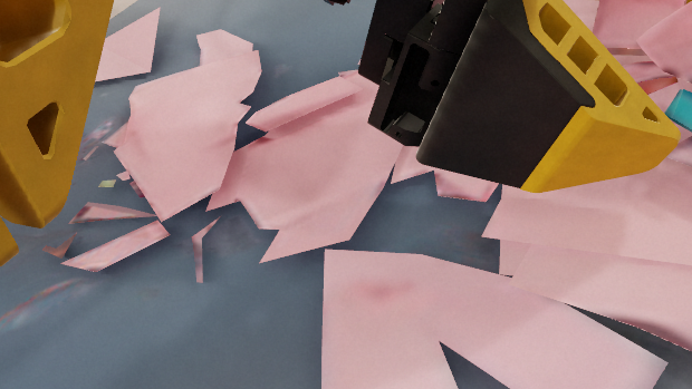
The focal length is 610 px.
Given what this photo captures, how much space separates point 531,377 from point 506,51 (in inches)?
3.28

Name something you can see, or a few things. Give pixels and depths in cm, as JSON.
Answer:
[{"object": "notched pink paper offcut", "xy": [410, 311], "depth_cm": 18.0}, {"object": "pink paper clipping", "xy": [164, 155], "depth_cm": 26.3}]

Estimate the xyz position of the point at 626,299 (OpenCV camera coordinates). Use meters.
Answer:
(0.074, 0.028, 0.170)

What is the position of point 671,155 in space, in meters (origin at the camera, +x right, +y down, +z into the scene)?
(0.097, -0.011, 0.196)

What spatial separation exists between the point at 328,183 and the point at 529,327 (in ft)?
0.308

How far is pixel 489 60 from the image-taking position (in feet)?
0.552

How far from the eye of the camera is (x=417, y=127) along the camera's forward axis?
20.8 centimetres

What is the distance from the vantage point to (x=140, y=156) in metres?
0.267

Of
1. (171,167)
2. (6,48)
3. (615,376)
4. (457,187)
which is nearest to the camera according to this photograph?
(6,48)

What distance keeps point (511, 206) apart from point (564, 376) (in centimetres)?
6.3

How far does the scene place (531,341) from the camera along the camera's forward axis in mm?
166

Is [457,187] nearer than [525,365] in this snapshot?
No

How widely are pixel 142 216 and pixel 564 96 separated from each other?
0.162 meters

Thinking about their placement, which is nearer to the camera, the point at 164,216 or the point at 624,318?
the point at 624,318

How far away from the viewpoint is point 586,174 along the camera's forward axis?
7.31 inches

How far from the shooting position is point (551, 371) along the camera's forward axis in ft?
0.518

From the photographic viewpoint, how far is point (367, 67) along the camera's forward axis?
22.2 centimetres

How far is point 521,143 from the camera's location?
18.1cm
